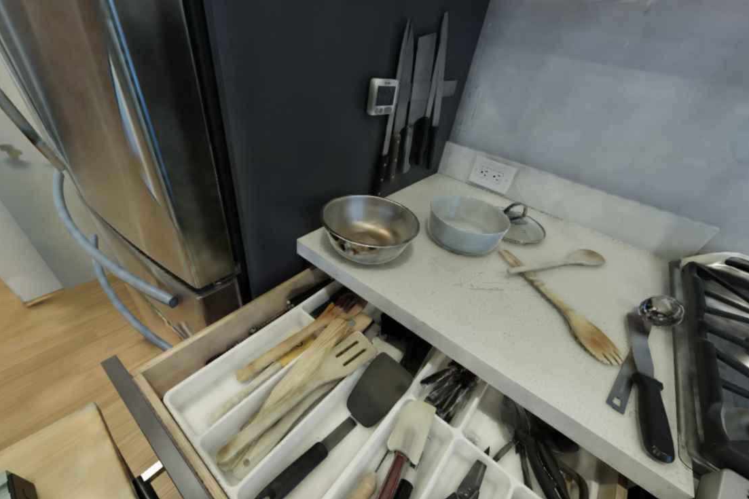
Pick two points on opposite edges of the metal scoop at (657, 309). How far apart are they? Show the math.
Physical size ≈ 6.2 cm
Edges: (650, 296), (667, 327)
Size in the image = √((667 - 650)² + (327 - 296)²) = 35 px
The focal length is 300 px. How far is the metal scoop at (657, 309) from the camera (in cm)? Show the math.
Depth = focal length × physical size / size in the image = 300 × 6.2 / 35 = 53.1 cm
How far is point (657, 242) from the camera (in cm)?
73.4
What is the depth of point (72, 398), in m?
1.19
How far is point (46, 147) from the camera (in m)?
0.59
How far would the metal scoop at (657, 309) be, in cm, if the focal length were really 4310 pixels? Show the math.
Depth = focal length × physical size / size in the image = 4310 × 6.2 / 35 = 763.5 cm
